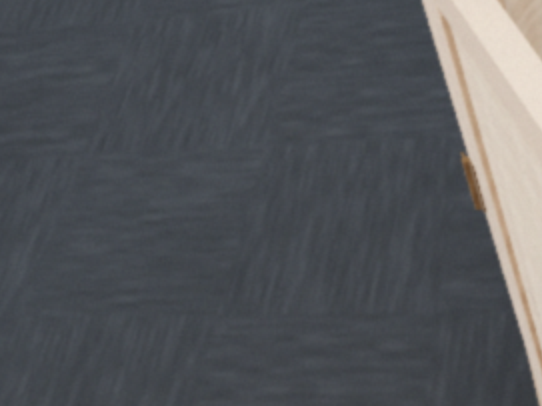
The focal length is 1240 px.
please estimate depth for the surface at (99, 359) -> approx. 277 centimeters
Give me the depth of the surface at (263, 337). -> approx. 266 centimeters
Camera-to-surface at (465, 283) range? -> approx. 258 centimeters
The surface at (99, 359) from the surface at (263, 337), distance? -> approx. 38 centimeters
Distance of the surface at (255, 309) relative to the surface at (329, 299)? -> approx. 17 centimeters
